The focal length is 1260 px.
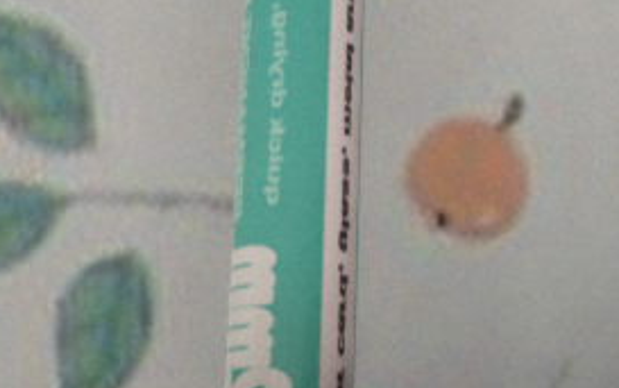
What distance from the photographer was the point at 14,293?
0.825 ft

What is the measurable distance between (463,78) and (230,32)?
4.9 cm

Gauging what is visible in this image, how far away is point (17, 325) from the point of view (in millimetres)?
251

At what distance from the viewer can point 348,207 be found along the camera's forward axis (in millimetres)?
158

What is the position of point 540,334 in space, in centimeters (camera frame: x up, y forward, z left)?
(-2.8, 25.2, -4.6)

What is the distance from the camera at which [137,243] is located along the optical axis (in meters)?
0.253

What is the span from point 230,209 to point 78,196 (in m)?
0.031

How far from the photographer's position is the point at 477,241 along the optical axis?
0.254 meters

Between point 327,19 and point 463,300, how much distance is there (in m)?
0.106

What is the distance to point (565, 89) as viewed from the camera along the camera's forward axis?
256mm

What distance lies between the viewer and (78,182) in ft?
0.832

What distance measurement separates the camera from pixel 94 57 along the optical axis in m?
0.256

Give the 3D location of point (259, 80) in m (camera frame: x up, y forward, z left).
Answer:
(0.015, 0.160, 0.006)

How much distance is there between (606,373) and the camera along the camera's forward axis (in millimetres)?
252

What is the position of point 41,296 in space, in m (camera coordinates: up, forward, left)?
(-0.020, 0.252, 0.054)

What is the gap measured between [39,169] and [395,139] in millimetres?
72
